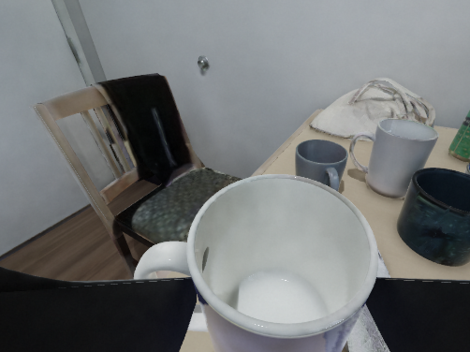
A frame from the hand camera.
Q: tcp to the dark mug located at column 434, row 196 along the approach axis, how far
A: 248 mm.
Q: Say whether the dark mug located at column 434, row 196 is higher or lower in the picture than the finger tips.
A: Higher.
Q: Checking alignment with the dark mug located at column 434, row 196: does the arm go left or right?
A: Right.
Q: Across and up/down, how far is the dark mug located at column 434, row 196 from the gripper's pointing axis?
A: Right by 262 mm, down by 73 mm.
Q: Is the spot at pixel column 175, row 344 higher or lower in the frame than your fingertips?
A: Lower.
